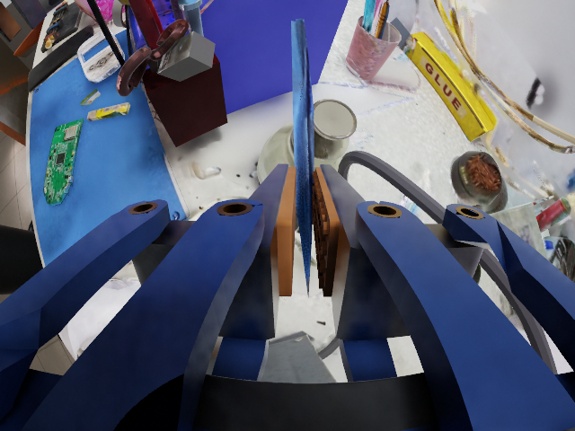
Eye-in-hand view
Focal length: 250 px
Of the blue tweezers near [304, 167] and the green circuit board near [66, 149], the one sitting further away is the green circuit board.
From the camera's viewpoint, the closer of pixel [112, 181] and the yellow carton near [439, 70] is pixel [112, 181].
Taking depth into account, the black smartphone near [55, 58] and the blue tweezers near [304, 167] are 0.50 m apart.
